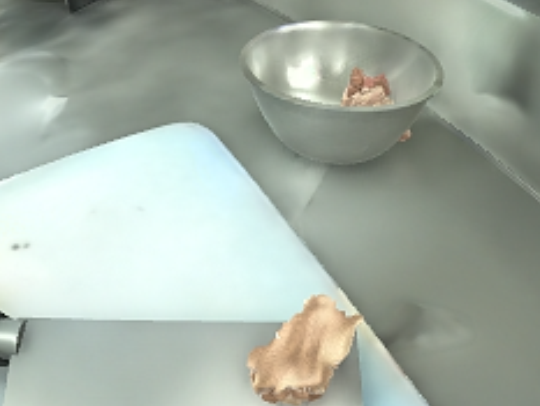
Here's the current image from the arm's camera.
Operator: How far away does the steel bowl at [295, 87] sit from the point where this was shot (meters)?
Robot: 0.540 meters
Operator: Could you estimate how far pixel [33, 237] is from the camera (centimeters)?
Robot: 39.6 centimeters
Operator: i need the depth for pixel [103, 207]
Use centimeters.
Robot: 42.1 centimeters
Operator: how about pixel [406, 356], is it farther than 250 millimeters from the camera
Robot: yes
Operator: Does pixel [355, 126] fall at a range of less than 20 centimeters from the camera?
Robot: no
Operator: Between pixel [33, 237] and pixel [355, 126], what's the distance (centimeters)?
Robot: 25.3 centimeters
